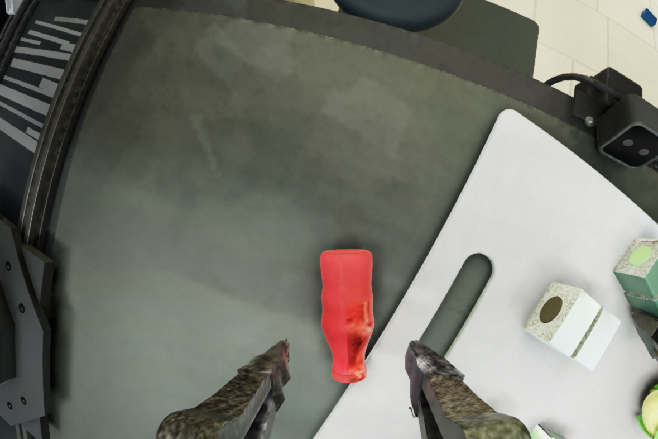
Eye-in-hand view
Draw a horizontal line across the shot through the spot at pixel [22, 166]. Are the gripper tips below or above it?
Below
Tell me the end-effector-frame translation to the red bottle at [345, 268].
Left 0.2cm, up 2.5cm, forward 3.7cm
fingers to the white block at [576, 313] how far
13.1cm
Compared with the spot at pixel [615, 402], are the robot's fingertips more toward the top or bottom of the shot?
Top
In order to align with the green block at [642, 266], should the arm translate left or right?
Right
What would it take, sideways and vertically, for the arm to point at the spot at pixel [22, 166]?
Left 30.5cm, up 8.1cm
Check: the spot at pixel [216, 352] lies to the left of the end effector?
Yes
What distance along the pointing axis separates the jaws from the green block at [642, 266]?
3.2cm
